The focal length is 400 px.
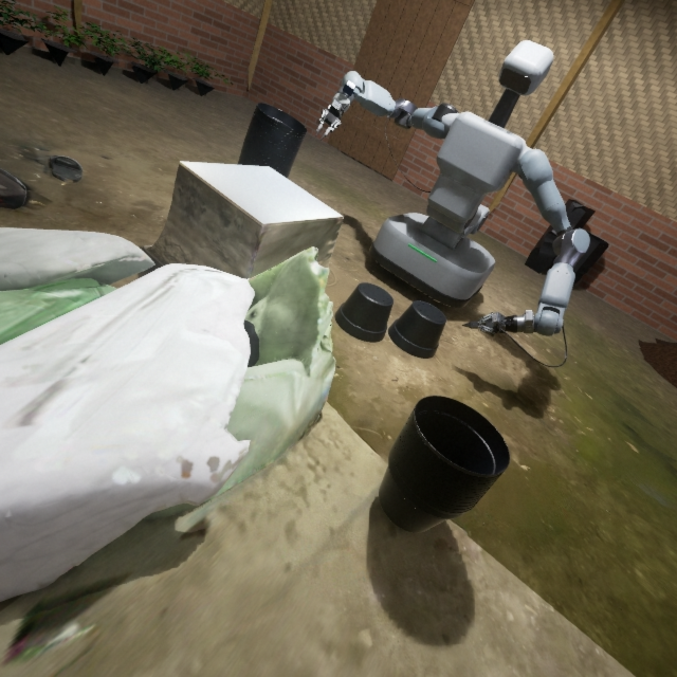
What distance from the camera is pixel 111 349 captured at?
73.9cm

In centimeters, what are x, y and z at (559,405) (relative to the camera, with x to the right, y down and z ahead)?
(94.7, 28.9, 172.1)

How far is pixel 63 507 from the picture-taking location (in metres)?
0.583

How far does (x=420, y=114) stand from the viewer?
1.805m

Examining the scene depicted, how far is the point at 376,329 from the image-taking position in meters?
1.550

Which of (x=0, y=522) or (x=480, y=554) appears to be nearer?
(x=0, y=522)

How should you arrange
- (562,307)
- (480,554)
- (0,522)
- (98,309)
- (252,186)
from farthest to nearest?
(562,307)
(252,186)
(480,554)
(98,309)
(0,522)

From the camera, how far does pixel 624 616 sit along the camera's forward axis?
100.6 centimetres

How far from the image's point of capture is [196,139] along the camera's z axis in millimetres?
2789

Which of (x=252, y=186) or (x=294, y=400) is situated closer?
(x=294, y=400)

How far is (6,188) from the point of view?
1.382 m

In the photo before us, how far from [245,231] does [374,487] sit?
806 mm

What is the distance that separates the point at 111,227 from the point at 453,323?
5.074ft

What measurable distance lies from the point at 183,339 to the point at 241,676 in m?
0.585

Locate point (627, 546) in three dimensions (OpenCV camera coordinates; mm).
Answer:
(875, 629, 1212)

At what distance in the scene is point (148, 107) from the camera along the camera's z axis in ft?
9.698

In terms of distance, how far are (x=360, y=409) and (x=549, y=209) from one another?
110.1cm
